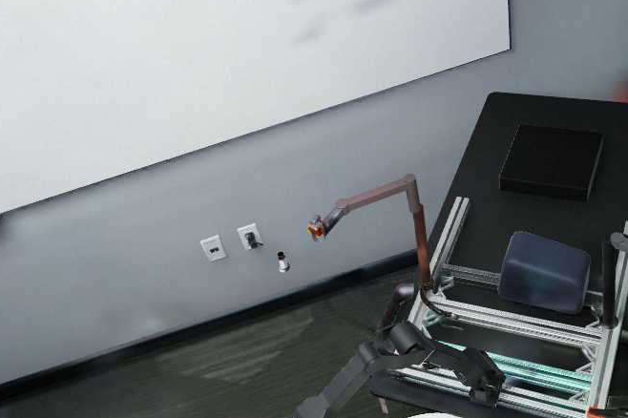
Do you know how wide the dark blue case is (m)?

0.20 meters

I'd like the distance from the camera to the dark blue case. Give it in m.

1.81 meters

